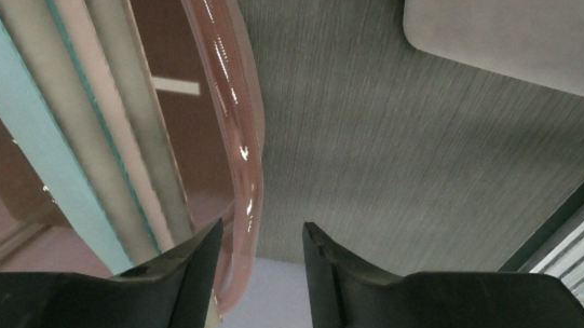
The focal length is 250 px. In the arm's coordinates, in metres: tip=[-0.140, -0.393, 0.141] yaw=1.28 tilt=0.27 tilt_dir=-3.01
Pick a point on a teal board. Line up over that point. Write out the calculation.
Teal board: pixel (30, 59)
Where the gripper would land: (287, 128)
Gap right in the picture ≈ -0.098 m
Gap up in the picture ≈ 0.075 m
Picture right, in the arm's axes = (cos(yaw), sin(yaw)) = (cos(1.28), sin(1.28)) = (0.287, 0.958)
Picture up, in the arm's axes = (-sin(yaw), cos(yaw)) = (-0.958, 0.287)
Move = gap right × picture right + gap up × picture up = -0.098 × (0.287, 0.958) + 0.075 × (-0.958, 0.287) = (-0.100, -0.072) m
New position = tip + move = (-0.140, -0.393) + (-0.100, -0.072) = (-0.240, -0.465) m
Length of the move = √((-0.100)² + (-0.072)²) = 0.123 m
Lined up before the move (within 0.02 m)? 0.123 ≥ 0.02, so no
